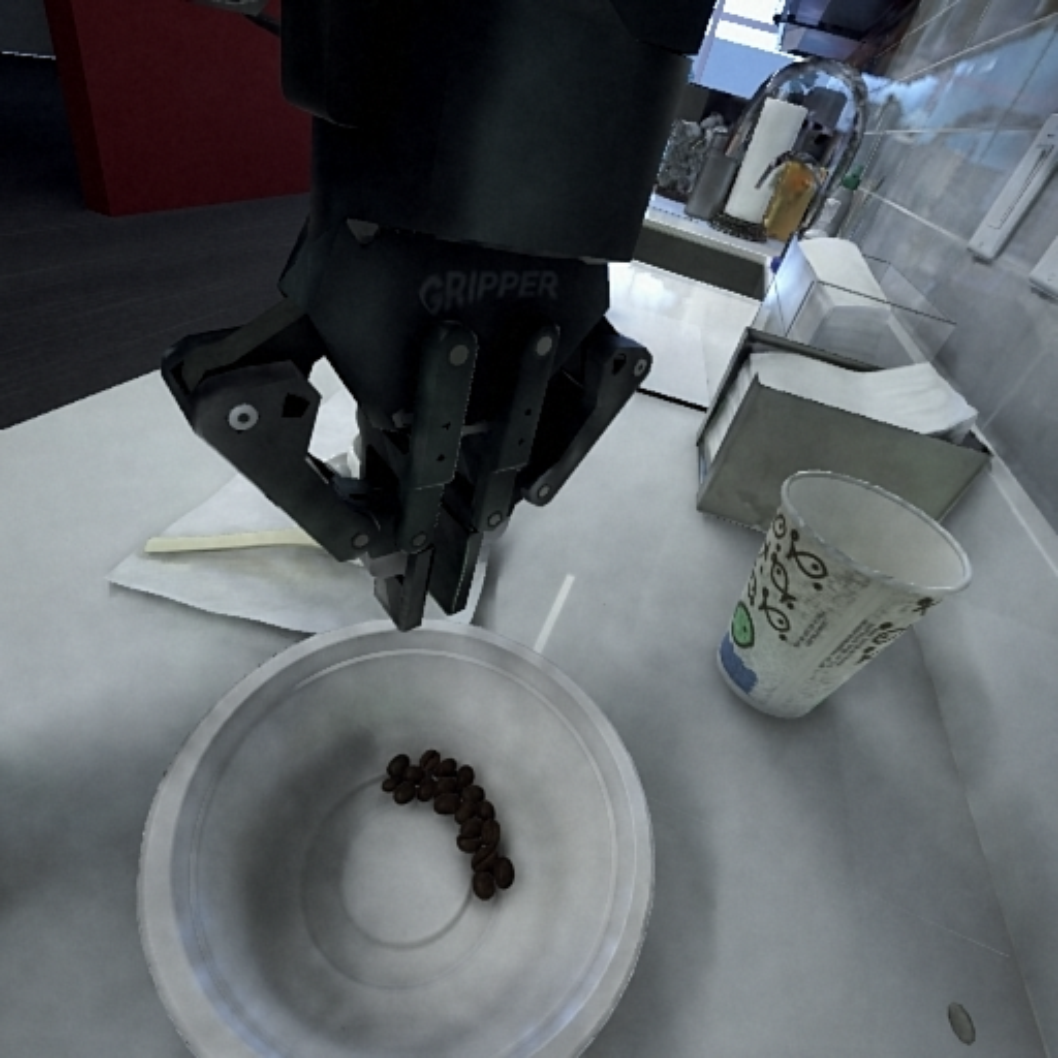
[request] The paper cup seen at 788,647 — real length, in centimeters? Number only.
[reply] 12.9
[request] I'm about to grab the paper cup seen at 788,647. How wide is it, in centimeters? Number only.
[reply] 7.8
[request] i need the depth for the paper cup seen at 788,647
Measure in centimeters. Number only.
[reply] 29.0
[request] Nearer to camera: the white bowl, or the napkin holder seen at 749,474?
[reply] white bowl
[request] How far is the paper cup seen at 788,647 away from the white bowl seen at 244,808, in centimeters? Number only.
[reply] 24.4
